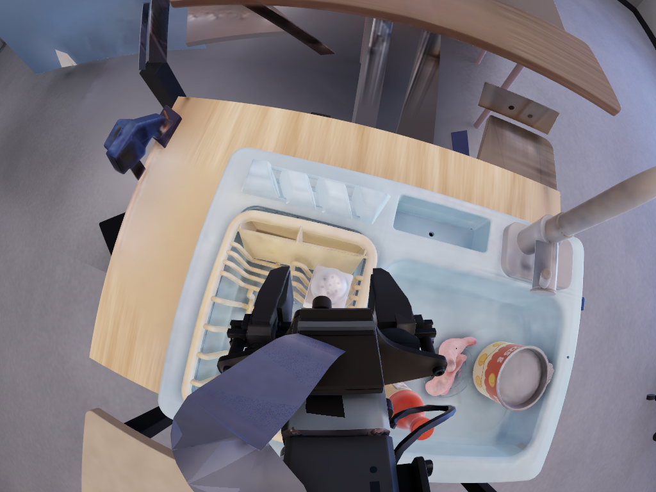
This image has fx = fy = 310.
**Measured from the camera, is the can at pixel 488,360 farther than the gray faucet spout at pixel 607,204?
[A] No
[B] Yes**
B

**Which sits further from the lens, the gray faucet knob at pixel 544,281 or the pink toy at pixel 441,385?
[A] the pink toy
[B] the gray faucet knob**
A

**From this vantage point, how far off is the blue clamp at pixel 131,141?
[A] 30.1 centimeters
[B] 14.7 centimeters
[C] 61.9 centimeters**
A

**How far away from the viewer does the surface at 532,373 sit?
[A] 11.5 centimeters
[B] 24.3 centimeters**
B

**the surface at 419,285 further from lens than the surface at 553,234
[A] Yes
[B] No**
A

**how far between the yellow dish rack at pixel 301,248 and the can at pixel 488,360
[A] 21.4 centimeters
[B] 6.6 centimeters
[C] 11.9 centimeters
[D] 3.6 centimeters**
A

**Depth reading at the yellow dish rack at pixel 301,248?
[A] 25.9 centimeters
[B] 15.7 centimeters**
A

